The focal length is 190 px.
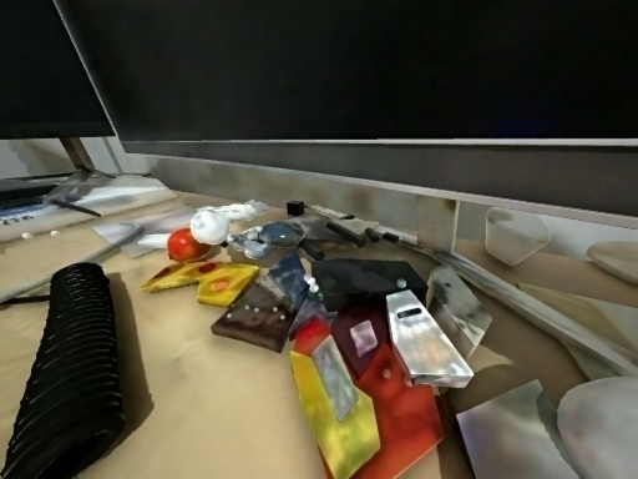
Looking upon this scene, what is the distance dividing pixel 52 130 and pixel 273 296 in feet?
1.345

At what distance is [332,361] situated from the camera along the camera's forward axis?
9.3 centimetres

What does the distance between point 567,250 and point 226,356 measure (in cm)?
45.5

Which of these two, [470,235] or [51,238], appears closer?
[51,238]

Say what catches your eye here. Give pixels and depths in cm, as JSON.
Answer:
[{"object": "silvery white angular block", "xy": [433, 353], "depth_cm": 8.5}, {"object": "black coiled cable", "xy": [74, 387], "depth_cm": 7.5}, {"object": "dark brown slab", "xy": [266, 313], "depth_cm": 12.3}, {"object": "black angular block", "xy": [353, 277], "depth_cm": 12.8}, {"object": "red angular block", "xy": [386, 424], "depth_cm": 7.5}, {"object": "smaller black monitor", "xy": [41, 41], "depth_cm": 21.3}]

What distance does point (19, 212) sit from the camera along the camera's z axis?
0.251 meters

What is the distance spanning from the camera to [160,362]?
0.104 meters

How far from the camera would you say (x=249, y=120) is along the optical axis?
10.3cm

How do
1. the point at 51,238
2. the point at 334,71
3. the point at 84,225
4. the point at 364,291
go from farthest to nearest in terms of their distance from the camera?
the point at 84,225 > the point at 51,238 > the point at 364,291 > the point at 334,71

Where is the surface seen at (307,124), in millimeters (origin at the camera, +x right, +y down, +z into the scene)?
(-5, -49, 80)

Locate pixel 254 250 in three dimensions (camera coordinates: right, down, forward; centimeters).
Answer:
(-5.4, 0.9, 15.7)

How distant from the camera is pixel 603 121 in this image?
35 mm

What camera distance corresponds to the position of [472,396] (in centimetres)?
8.9

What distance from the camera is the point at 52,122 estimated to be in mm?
257

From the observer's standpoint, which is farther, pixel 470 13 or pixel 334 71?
pixel 334 71

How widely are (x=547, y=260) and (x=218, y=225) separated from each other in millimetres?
304

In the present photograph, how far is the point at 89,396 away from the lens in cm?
7.3
